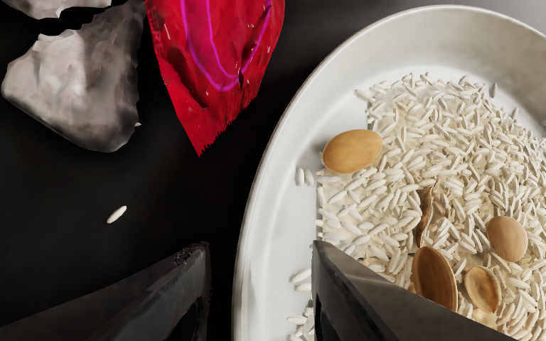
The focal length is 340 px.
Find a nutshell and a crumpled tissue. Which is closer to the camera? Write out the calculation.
Nutshell: pixel (352, 158), depth ≈ 10.0 cm
Crumpled tissue: pixel (82, 76), depth ≈ 7.8 cm
Comparison: 7.8 < 10.0
Closer to the camera: crumpled tissue
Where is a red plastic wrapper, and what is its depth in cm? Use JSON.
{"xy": [210, 84], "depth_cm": 7.4}
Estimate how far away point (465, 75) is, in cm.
13.5
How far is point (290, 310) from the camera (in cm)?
9.5
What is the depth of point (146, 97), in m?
0.095
